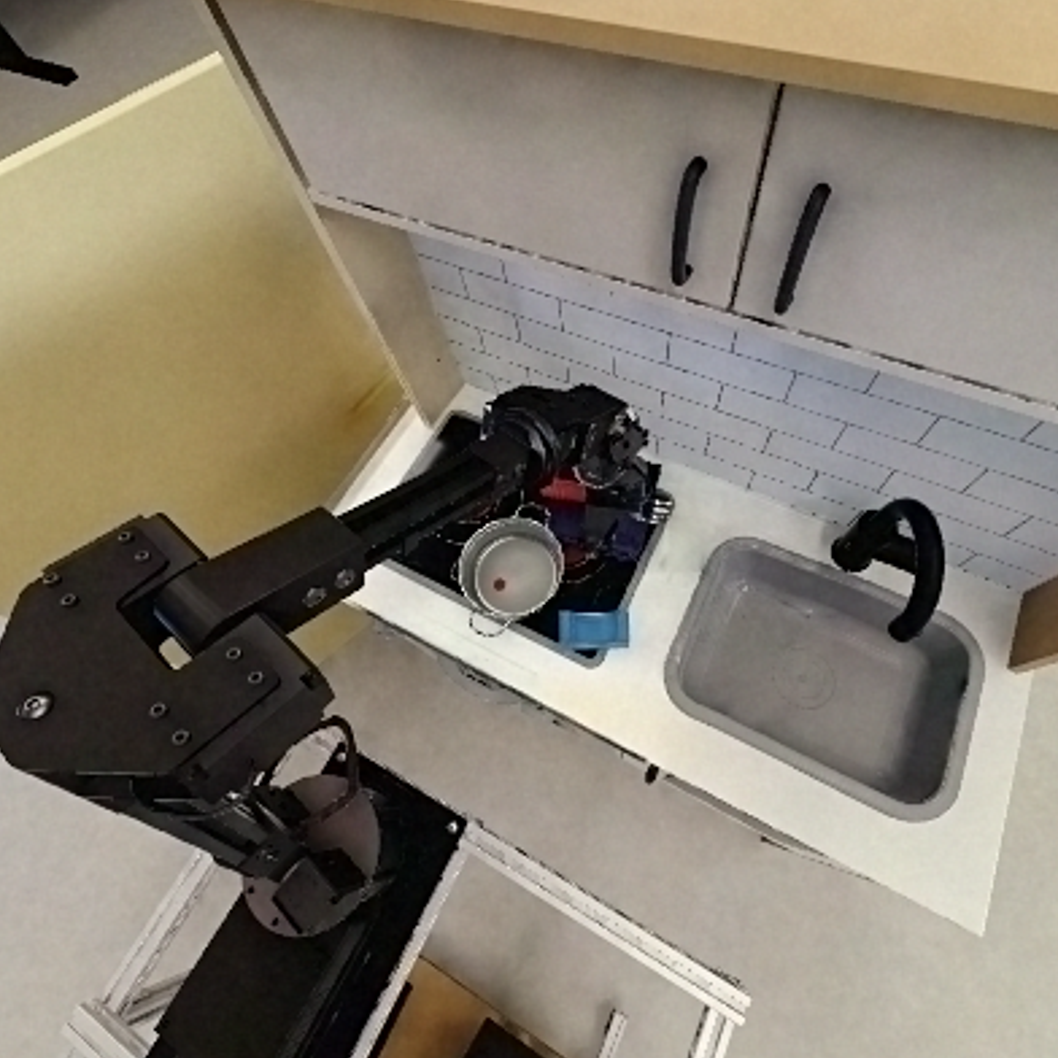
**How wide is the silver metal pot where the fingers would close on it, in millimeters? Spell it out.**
One hundred millimetres

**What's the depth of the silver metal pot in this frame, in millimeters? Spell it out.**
Five hundred seventy-six millimetres

